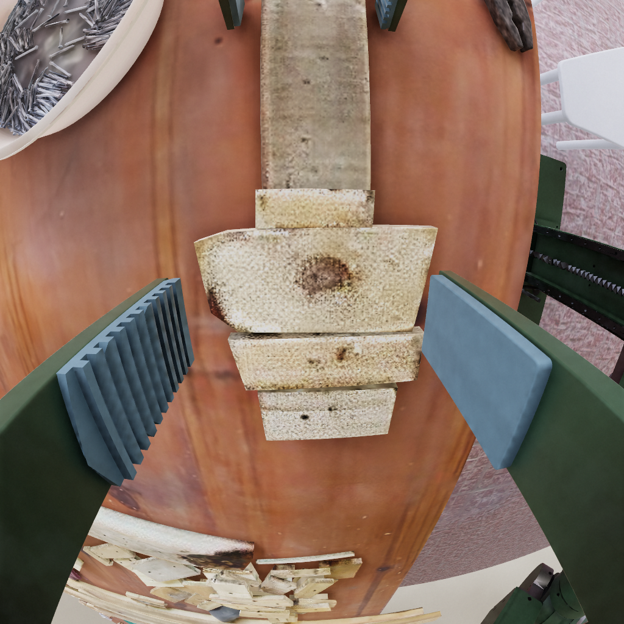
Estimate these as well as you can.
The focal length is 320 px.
the white plastic bowl at pixel (122,47) distance from viewpoint = 3.7 inches.
the large wooden block at pixel (348,299) camera depth = 5.6 inches.
dist the surface at (265,393) to the small thin wooden block at pixel (351,209) = 3.9 inches.
lens-to-small thin wooden block at pixel (351,209) distance = 5.0 inches.
the surface at (265,393) or the surface at (506,603) in front = The surface at (265,393).
depth at the surface at (358,25) = 4.1 inches.
foreground pick, the surface at (263,105) vs the surface at (538,308) = The surface at (263,105).
